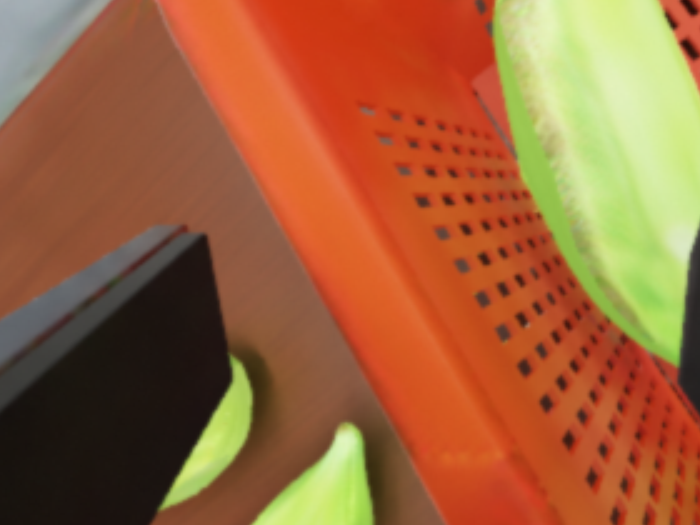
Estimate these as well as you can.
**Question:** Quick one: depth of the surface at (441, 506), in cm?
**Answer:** 8.9

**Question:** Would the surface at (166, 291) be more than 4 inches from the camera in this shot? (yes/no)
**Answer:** no

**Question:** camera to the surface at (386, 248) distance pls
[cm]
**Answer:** 9.2

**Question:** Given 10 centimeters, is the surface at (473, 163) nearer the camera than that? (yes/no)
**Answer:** no

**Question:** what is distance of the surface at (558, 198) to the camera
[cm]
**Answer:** 13.9

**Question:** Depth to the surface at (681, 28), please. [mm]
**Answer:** 158

